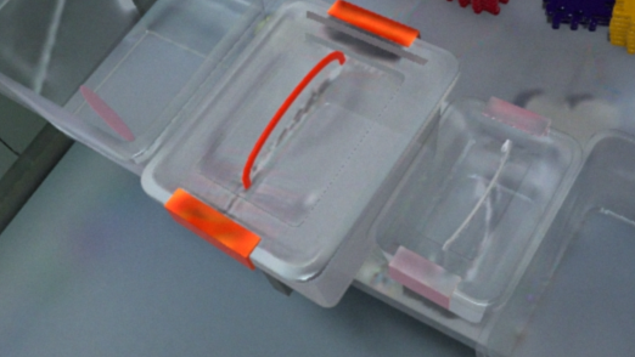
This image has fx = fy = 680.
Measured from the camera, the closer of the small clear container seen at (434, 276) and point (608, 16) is the small clear container seen at (434, 276).
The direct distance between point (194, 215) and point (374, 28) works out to 169 mm.
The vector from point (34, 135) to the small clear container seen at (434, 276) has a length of 963 mm.
